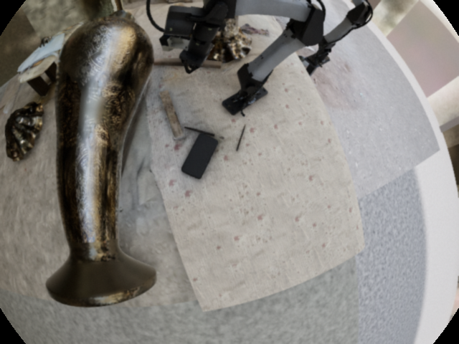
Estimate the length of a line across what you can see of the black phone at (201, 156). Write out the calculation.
Physical size: about 7.4 cm
Edge pixels: (190, 151), (210, 161)
Apparent size = sqrt((210 - 190)^2 + (161 - 151)^2) = 22 px
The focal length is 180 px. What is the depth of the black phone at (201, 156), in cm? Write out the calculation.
Depth = focal length * physical size / apparent size = 180 * 7.4 / 22 = 60.5 cm
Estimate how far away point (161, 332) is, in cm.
42.7
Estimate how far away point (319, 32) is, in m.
0.334
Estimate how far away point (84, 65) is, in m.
0.306
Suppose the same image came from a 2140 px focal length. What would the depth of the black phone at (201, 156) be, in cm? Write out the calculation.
Depth = focal length * physical size / apparent size = 2140 * 7.4 / 22 = 719.8 cm
